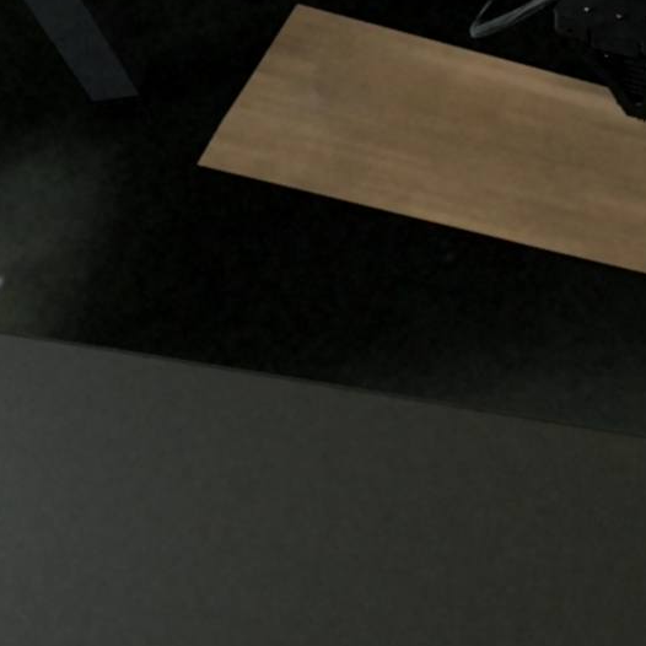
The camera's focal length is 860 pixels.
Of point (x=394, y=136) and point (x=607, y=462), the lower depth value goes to point (x=607, y=462).
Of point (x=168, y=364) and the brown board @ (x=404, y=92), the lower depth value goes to point (x=168, y=364).
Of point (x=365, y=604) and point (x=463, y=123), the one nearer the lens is point (x=365, y=604).
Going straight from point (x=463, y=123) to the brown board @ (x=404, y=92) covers 5cm.
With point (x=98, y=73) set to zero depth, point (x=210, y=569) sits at -36cm.
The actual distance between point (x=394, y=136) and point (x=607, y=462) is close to 37cm.
